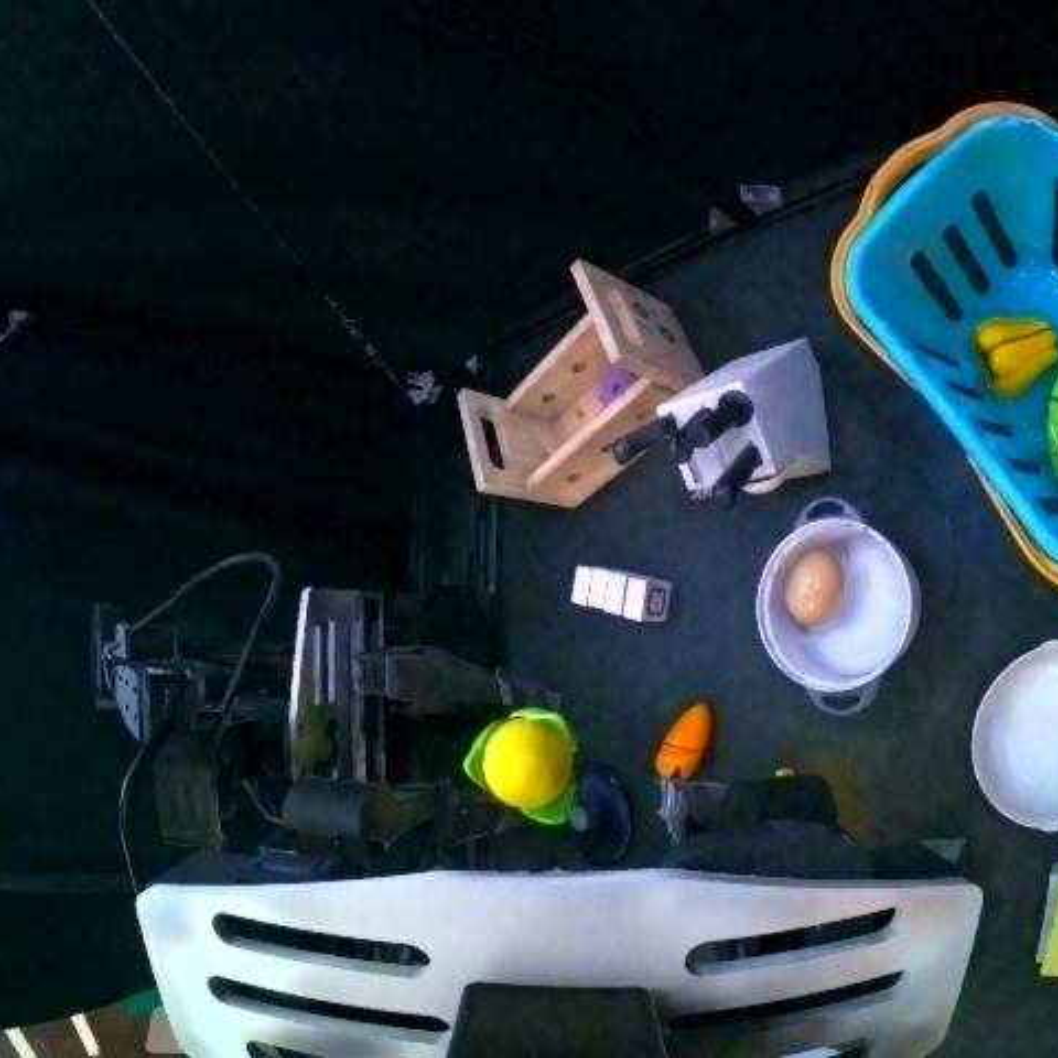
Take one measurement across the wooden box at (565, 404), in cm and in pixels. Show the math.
True span ≈ 24.9 cm
Edge pixels: (488, 493), (658, 301)
Span in pixels = √((658 − 488)² + (493 − 301)²) = 256 px
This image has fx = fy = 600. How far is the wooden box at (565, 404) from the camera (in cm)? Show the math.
Distance from the camera = focal length × true span / span in pixels = 600 × 24.9 / 256 = 58.4 cm
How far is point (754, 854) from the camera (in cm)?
8.1
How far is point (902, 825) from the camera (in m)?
0.348
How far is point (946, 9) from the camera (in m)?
0.224
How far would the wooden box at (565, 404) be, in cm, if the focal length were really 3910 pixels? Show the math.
Distance from the camera = focal length × true span / span in pixels = 3910 × 24.9 / 256 = 380.3 cm
